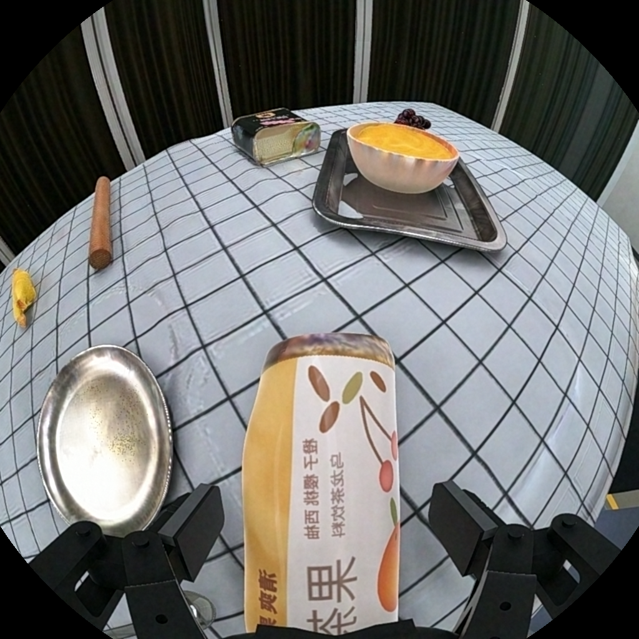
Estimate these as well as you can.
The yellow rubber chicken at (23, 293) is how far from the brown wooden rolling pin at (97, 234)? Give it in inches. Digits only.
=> 5
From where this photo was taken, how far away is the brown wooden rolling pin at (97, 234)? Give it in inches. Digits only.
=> 7
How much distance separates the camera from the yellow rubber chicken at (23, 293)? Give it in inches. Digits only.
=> 6
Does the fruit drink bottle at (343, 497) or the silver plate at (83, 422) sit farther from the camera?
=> silver plate
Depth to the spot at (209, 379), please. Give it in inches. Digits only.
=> 6
